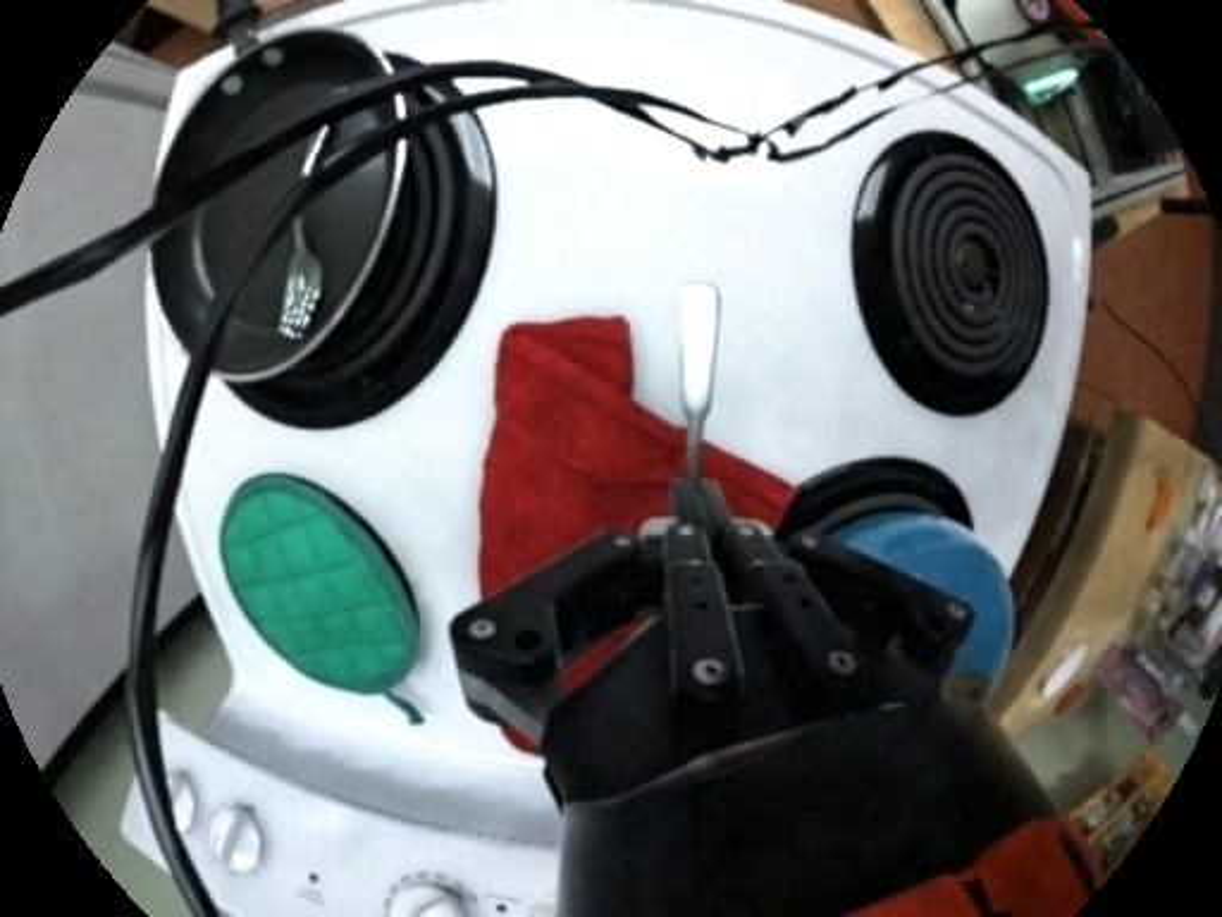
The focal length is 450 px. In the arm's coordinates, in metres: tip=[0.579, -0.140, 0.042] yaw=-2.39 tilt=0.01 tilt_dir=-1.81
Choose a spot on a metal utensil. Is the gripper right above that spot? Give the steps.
Metal utensil: at (301, 266)
Where the gripper would land: (665, 444)
Error right in the picture: about -0.208 m
Error up in the picture: about 0.103 m
Picture right, in the arm's axes = (cos(yaw), sin(yaw)) = (cos(-2.39), sin(-2.39)) = (-0.731, -0.683)
Picture up, in the arm's axes = (-sin(yaw), cos(yaw)) = (0.683, -0.731)
Move = error right * picture right + error up * picture up = -0.208 * (-0.731, -0.683) + 0.103 * (0.683, -0.731) = (0.222, 0.067) m
Target = tip + move = (0.579, -0.140) + (0.222, 0.067) = (0.801, -0.073) m
Length of the move = sqrt(0.222^2 + 0.067^2) = 0.232 m
Lined up (within 0.02 m)? 0.232 >= 0.02, so no
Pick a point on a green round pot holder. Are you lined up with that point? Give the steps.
Green round pot holder: at (316, 614)
Where the gripper would land: (665, 444)
Error right in the picture: about -0.240 m
Error up in the picture: about -0.133 m
Picture right, in the arm's axes = (cos(yaw), sin(yaw)) = (cos(-2.39), sin(-2.39)) = (-0.731, -0.683)
Picture up, in the arm's axes = (-sin(yaw), cos(yaw)) = (0.683, -0.731)
Move = error right * picture right + error up * picture up = -0.240 * (-0.731, -0.683) + (-0.133) * (0.683, -0.731) = (0.085, 0.261) m
Target = tip + move = (0.579, -0.140) + (0.085, 0.261) = (0.664, 0.121) m
Length of the move = sqrt(0.085^2 + 0.261^2) = 0.274 m
Lined up (within 0.02 m)? 0.274 >= 0.02, so no
